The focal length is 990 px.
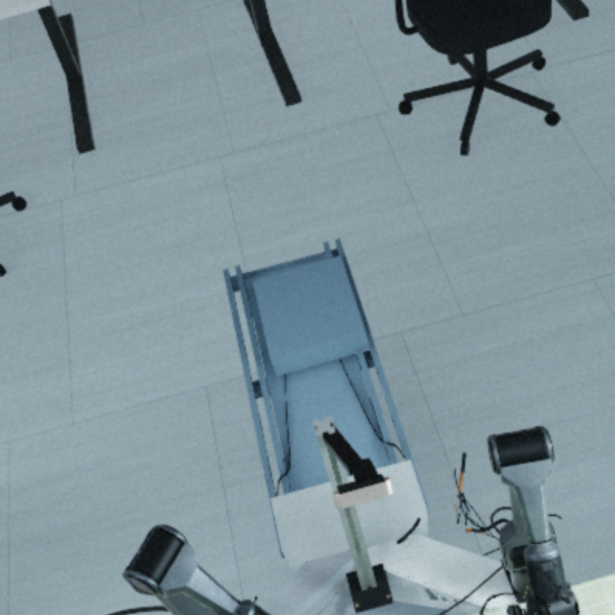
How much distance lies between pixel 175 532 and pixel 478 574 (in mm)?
655

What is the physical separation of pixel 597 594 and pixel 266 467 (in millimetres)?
736

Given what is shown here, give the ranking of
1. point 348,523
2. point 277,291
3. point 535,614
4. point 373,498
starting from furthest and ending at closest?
point 277,291, point 348,523, point 535,614, point 373,498

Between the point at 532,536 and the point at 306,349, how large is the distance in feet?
2.85

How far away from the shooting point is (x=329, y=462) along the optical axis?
157.9 cm

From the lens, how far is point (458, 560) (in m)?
1.93

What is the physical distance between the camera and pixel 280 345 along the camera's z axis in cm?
231.8

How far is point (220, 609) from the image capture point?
1563 mm

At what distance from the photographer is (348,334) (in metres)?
2.30

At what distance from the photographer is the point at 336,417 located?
2.25 meters

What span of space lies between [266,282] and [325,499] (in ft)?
2.03

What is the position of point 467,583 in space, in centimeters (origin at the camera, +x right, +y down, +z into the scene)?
(30.7, 52.9, 189.8)

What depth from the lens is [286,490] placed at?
2124 mm

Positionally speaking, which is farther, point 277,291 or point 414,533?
point 277,291

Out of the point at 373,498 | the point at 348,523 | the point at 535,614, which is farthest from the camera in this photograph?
the point at 348,523

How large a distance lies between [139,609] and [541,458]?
0.88 metres

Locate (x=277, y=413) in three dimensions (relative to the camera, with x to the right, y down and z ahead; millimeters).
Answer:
(-69, 245, 2284)

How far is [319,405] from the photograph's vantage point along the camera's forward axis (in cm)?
227.8

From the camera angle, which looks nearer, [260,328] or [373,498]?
[373,498]

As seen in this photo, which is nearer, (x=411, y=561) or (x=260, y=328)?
(x=411, y=561)

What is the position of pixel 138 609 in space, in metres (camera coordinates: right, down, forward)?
(-0.333, 0.595, 1.963)

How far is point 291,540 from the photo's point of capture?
2.03 meters

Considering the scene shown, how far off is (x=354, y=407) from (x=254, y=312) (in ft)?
1.32
